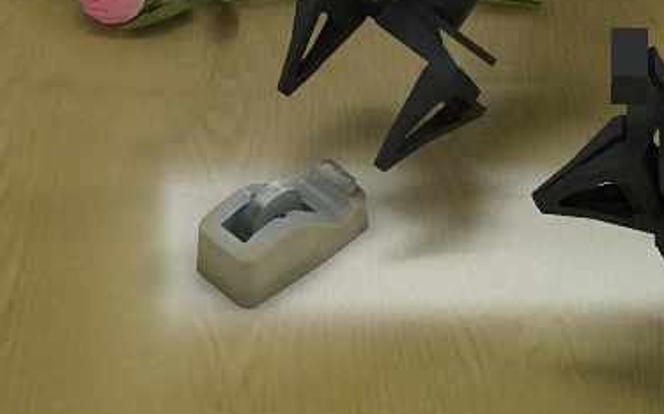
Query: Please tell me the depth of the point at (443, 345) as seen from the camera. Report lengths in metres. Tell me briefly.
Result: 2.95 m.
Query: From the viewpoint of this shot, is the grey tape dispenser near (255, 237) under 5 m away? (Y/N)
Result: Y
Query: Estimate how far from the lens the point at (223, 207) is. Report lengths in metres. Tell me briefly.
Result: The point at (223, 207) sits about 2.96 m away.
Query: Could you tell me how far apart the grey tape dispenser near (255, 237) and the point at (223, 207) really are (metres)? Tell me briefly.
Result: 0.03 m
Query: distance the point at (579, 188) and the point at (480, 98)
Report lengths in metres. Tell me briefly.
Result: Approximately 0.29 m.
